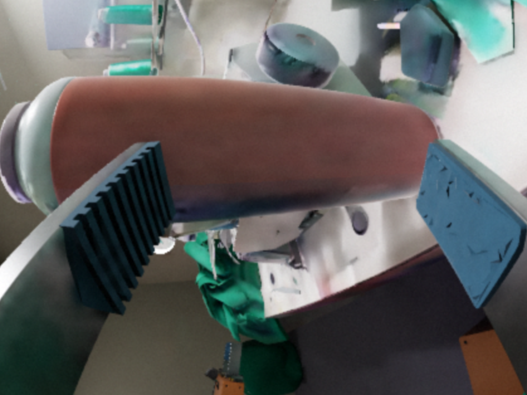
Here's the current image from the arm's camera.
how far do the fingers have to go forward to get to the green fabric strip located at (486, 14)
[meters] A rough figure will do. 0.11 m
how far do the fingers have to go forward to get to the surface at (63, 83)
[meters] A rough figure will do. 0.04 m
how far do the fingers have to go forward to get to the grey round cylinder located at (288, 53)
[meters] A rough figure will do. 0.16 m
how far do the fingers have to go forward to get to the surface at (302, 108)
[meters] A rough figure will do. 0.08 m
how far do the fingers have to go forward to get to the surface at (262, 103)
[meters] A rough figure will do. 0.07 m
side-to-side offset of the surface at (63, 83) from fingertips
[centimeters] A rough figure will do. left: 12 cm
